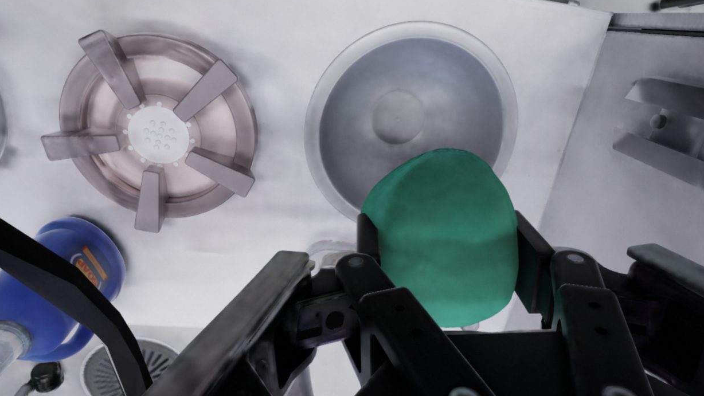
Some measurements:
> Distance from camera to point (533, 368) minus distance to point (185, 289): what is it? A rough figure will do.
-28 cm
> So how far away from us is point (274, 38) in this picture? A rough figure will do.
30 cm
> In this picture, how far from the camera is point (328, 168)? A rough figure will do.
35 cm
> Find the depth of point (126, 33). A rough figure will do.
29 cm
